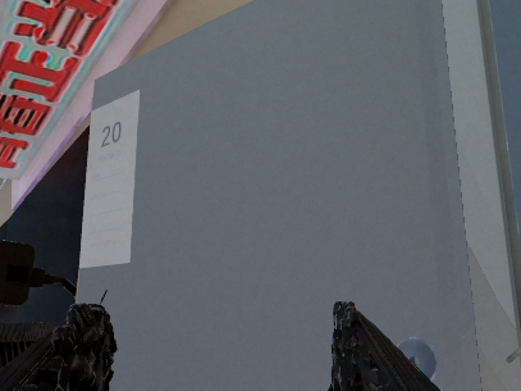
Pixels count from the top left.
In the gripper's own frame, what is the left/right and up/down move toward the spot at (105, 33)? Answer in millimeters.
left: 131 and down: 44
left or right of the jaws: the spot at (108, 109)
left
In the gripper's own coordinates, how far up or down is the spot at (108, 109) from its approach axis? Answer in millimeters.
down: 38
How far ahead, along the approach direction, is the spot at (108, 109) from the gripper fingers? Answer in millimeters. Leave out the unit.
213
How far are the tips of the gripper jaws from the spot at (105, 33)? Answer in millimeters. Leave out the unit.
446
